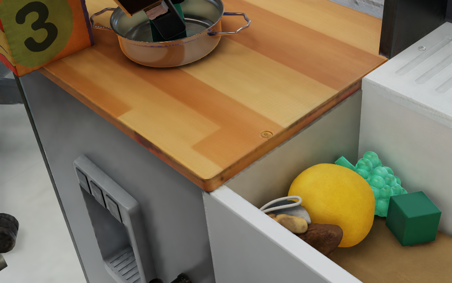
To grasp the green block near (x=410, y=218), the gripper must open about 0.047 metres.
The distance from the camera to the green block near (x=410, y=218) is 0.481 metres.
